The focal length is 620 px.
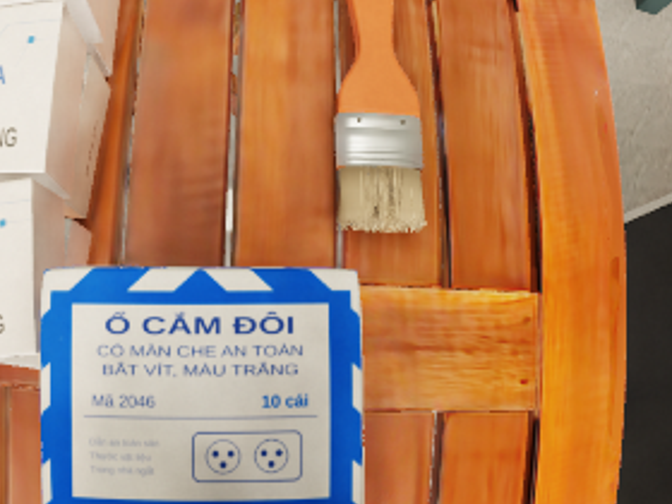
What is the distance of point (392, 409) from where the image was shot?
24.2 cm

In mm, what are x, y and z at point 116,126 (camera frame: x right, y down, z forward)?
(-89, -52, 239)

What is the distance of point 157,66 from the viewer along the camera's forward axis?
0.245 metres

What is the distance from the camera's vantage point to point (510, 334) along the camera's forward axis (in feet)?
0.833

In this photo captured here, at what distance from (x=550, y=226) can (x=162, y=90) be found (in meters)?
0.177

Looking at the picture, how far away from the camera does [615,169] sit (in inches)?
10.80

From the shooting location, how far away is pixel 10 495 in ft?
0.693

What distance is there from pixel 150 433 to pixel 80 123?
0.124 metres

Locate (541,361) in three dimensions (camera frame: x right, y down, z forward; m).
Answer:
(0.089, 0.046, 0.255)

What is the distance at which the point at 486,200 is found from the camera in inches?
10.26

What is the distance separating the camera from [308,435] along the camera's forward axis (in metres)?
0.140

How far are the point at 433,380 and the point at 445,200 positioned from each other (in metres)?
0.075

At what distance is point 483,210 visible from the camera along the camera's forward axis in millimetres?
260

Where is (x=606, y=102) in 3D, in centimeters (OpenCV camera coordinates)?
(13.3, -7.1, 27.9)

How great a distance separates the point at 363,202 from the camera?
24.1 cm
